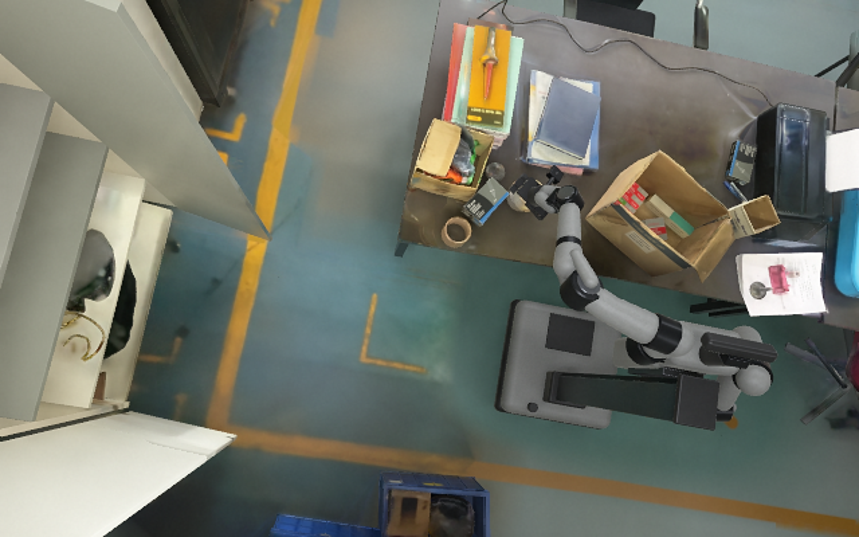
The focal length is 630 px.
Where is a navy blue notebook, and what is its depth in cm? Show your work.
Position in the image: (554, 126)
Edges: (542, 110), (592, 126)
Apparent size = √((592 − 542)² + (126 − 110)²) = 52 px
Physical size ≈ 18.4 cm
Distance = focal length × physical size / apparent size = 630 × 18.4 / 52 = 222.9 cm
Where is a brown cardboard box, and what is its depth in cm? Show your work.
Position in the image: (685, 193)
Edges: (616, 178), (716, 264)
Apparent size = √((716 − 616)² + (264 − 178)²) = 132 px
Physical size ≈ 41.6 cm
Distance = focal length × physical size / apparent size = 630 × 41.6 / 132 = 198.5 cm
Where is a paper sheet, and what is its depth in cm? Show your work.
Position in the image: (799, 298)
Edges: (779, 253), (781, 315)
Apparent size = √((781 − 779)² + (315 − 253)²) = 62 px
Physical size ≈ 21.4 cm
Distance = focal length × physical size / apparent size = 630 × 21.4 / 62 = 217.5 cm
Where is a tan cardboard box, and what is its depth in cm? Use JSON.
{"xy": [436, 138], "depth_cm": 192.9}
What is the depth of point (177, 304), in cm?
265.9
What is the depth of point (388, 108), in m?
2.905
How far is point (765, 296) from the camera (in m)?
2.180
